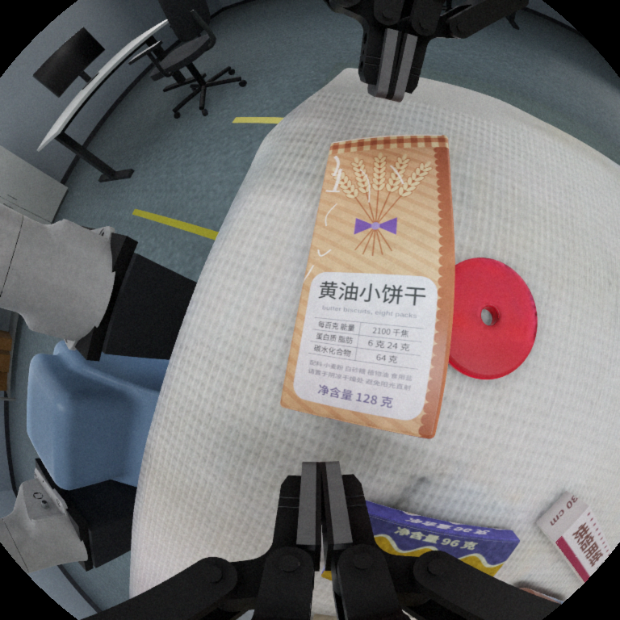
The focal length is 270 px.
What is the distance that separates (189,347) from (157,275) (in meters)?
0.167

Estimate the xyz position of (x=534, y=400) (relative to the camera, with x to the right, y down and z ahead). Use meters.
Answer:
(0.183, 0.073, 0.155)

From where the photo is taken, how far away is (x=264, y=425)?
0.674 ft

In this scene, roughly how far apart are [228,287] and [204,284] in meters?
0.029

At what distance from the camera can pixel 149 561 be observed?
0.654 ft

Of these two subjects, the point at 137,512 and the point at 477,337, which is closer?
the point at 477,337

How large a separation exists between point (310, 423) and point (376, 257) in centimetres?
13.5

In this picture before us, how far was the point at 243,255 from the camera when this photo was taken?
0.241 m

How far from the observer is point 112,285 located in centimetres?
27.0

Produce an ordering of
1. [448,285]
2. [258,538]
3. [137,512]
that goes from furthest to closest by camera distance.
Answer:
[137,512] > [258,538] > [448,285]

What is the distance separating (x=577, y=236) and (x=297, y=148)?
12.38 inches

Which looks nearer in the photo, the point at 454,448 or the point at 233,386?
the point at 454,448

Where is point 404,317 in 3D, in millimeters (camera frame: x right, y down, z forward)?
(49, 4, 134)

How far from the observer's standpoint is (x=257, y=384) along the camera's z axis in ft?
0.701

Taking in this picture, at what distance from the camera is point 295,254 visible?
228 mm

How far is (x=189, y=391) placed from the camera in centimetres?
22.7

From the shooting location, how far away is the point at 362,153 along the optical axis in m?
0.168
